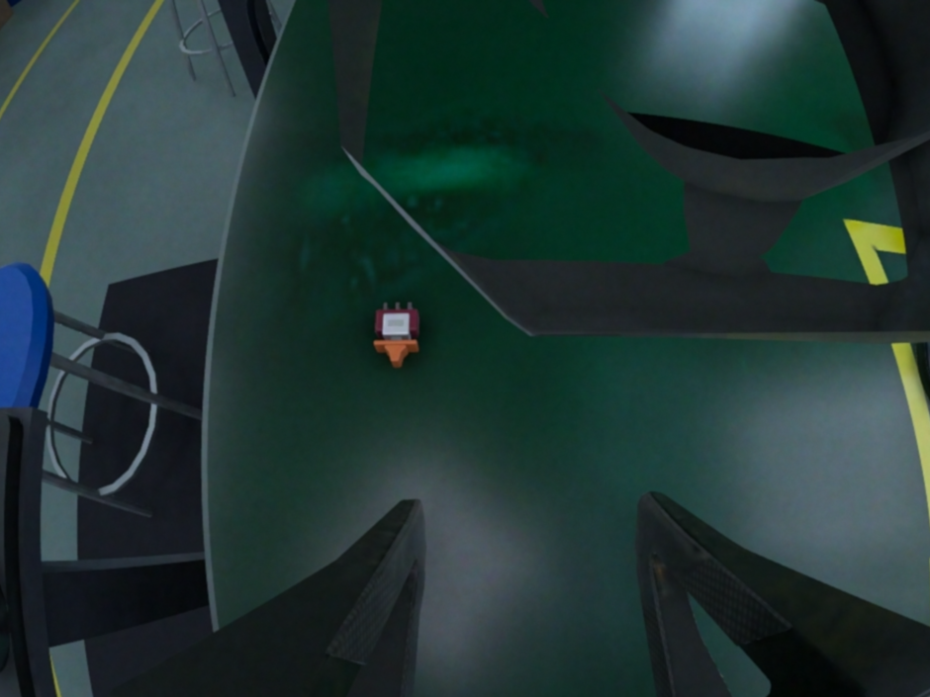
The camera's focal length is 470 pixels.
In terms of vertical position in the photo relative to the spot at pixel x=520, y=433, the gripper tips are further down.
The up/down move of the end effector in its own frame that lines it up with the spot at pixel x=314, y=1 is 20.8 centimeters up.
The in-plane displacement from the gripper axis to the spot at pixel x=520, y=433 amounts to 0.1 centimeters right and 1.4 centimeters down.
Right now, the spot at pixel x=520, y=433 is 5.9 centimeters from the gripper tips.
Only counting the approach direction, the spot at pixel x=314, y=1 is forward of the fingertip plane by 25.0 centimeters.
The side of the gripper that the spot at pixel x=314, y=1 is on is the left.
